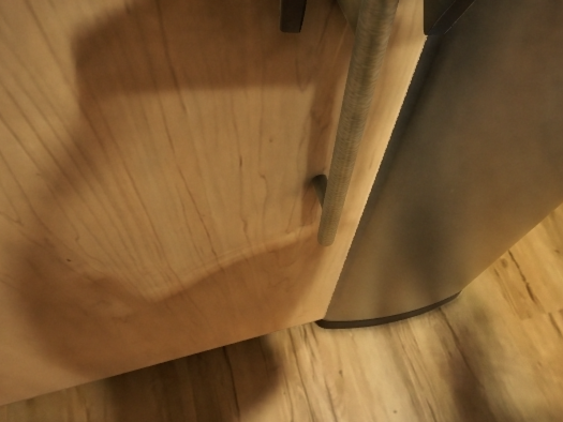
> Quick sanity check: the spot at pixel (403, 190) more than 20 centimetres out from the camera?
yep
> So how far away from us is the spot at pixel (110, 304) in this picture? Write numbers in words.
thirty-seven centimetres
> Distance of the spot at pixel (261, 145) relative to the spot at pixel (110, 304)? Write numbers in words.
twenty-two centimetres
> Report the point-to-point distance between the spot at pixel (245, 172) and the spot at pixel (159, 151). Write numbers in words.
five centimetres
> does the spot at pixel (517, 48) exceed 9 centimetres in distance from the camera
yep
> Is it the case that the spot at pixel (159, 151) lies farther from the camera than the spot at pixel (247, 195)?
nope
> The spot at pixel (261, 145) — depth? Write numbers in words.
twenty-three centimetres
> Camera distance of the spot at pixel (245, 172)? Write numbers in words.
twenty-five centimetres
